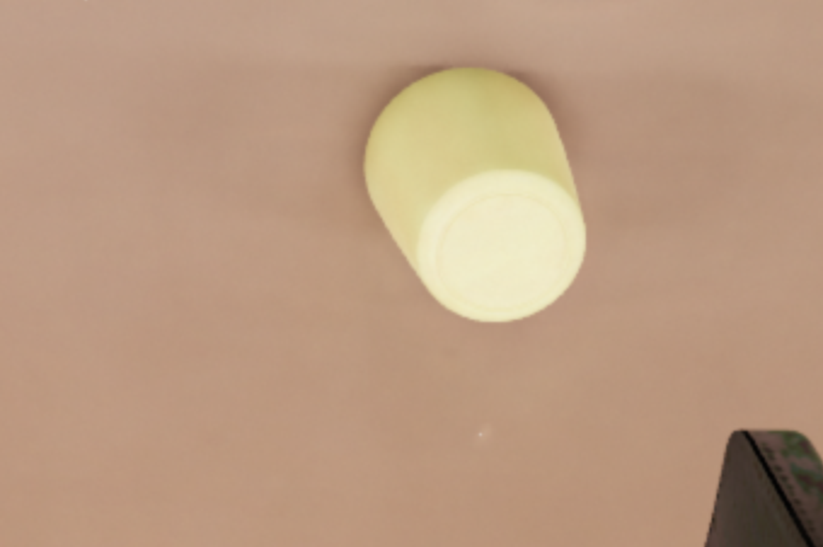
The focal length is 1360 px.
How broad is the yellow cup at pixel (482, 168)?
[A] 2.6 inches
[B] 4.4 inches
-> [A] 2.6 inches
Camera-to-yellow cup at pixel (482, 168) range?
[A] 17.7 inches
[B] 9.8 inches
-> [A] 17.7 inches
